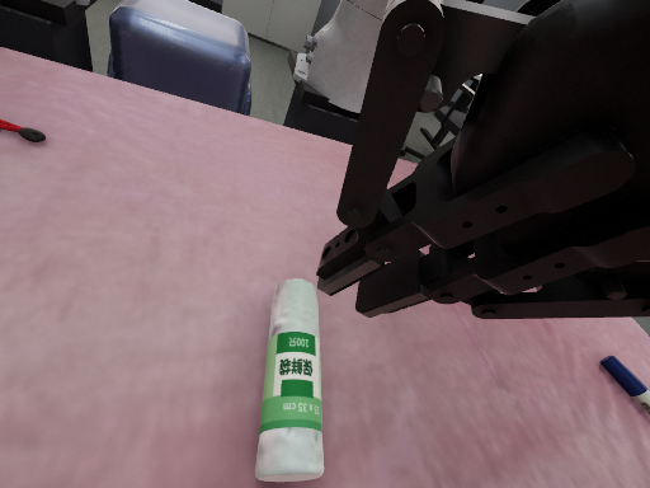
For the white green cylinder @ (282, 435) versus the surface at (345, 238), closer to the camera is the surface at (345, 238).
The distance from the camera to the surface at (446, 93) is 6.9 cm.
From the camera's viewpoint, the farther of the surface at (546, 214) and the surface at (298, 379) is the surface at (298, 379).
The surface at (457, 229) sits 8.2 cm from the camera.
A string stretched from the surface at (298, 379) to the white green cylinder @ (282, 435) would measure 2.8 cm.
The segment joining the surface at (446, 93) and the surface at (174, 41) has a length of 54.1 cm.
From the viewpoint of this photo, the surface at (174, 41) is 45.5 cm away.
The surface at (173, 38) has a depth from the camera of 45.4 cm.
